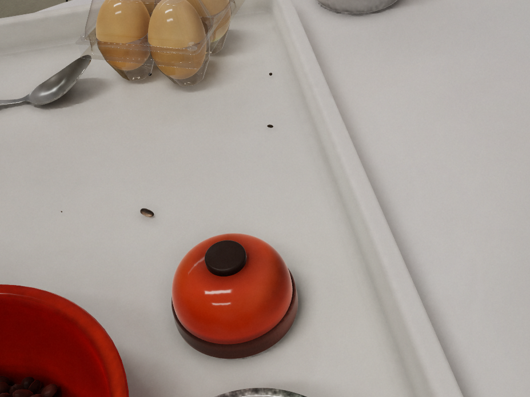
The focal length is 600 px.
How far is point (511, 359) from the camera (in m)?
0.313
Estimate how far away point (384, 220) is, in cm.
34.3
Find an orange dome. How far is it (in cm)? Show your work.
Position in the image: (243, 308)
Endpoints: (171, 295), (297, 295)
Apparent span = 297 - 171 = 126 px
Real span ≈ 6.8 cm
Depth = focal length * real span / apparent span = 600 * 6.8 / 126 = 32.4 cm
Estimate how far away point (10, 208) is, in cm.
41.4
